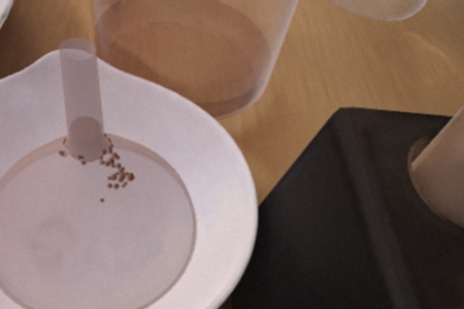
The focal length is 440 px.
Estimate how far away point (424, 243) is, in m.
0.101
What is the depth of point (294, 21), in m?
0.300
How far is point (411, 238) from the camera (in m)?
0.101
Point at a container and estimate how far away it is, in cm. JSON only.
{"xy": [52, 210], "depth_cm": 12.8}
